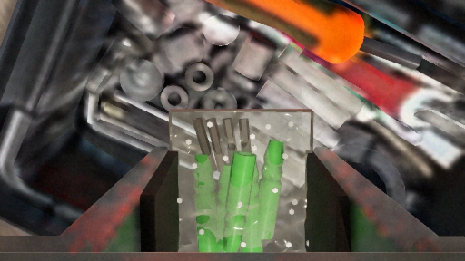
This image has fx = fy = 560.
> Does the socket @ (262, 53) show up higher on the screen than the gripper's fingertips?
yes
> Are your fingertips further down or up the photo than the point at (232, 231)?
up
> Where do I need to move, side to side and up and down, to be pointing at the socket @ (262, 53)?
0.7 centimetres right, 4.2 centimetres up
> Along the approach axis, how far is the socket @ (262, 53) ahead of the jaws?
2.7 centimetres
